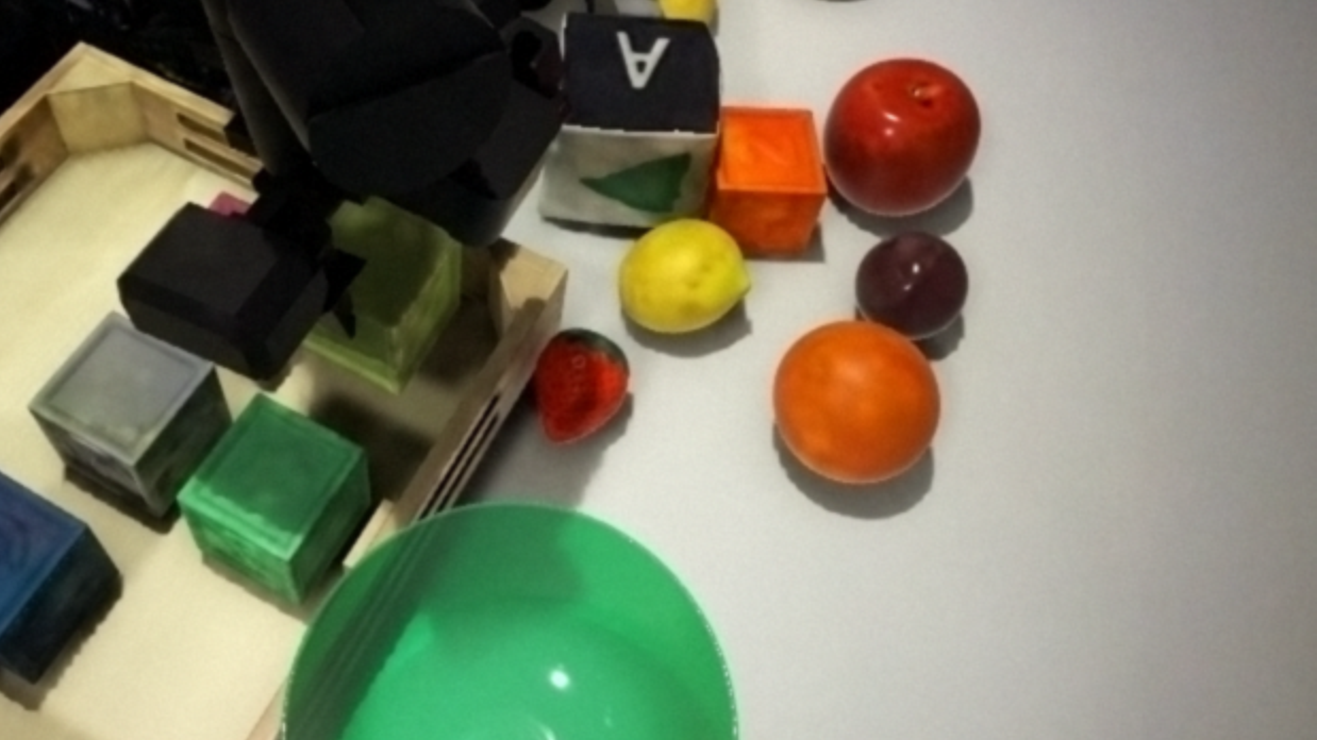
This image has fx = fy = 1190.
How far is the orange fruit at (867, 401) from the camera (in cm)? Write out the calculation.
Physical span ≈ 7.0 cm
Opposite edges: (772, 401), (940, 401)
Span in pixels = 940 - 772 = 168 px
Distance = focal length × physical span / span in pixels = 1190 × 7.0 / 168 = 49.6 cm
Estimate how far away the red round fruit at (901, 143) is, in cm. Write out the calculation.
Physical span ≈ 7.9 cm
Opposite edges: (901, 57), (901, 214)
Span in pixels = 214 - 57 = 157 px
Distance = focal length × physical span / span in pixels = 1190 × 7.9 / 157 = 59.9 cm
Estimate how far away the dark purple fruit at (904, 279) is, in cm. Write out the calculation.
Physical span ≈ 5.0 cm
Opposite edges: (861, 260), (963, 306)
Span in pixels = √((963 - 861)² + (306 - 260)²) = 112 px
Distance = focal length × physical span / span in pixels = 1190 × 5.0 / 112 = 53.1 cm
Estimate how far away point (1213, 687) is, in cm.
49.7
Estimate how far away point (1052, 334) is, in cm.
59.4
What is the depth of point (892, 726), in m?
0.484
